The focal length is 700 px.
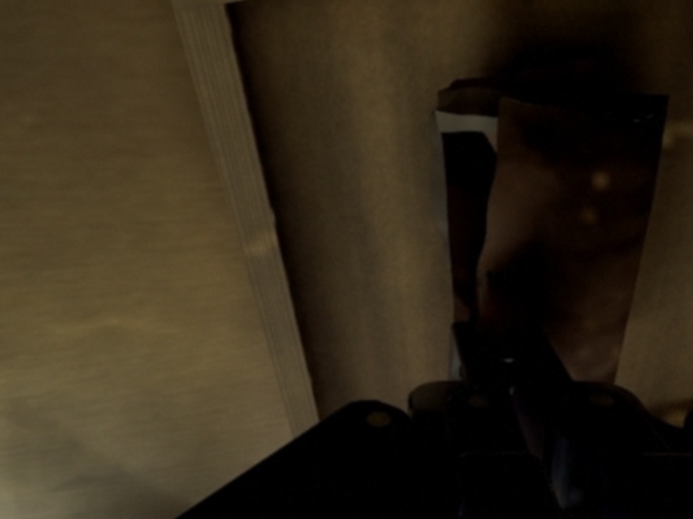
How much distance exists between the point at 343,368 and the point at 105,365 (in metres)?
0.067

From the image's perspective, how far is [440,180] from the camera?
0.164 meters

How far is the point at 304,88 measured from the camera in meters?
0.144

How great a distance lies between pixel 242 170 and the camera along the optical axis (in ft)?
0.438

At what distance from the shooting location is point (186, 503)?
0.789 feet

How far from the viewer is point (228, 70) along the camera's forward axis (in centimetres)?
12.1

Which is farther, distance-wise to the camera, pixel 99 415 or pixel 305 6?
pixel 99 415

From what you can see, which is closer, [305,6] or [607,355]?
[305,6]

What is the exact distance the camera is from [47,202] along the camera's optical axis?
0.518 feet

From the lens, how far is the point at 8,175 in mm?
152

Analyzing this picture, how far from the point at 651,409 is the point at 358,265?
0.424ft

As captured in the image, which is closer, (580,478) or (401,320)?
(580,478)

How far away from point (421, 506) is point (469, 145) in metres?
0.072

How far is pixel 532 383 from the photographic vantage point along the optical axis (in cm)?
14.0

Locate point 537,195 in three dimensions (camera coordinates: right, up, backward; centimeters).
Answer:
(3.8, 1.3, -14.0)

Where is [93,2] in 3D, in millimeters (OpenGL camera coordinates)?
(-48, 49, -133)

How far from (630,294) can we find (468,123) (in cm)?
5.9
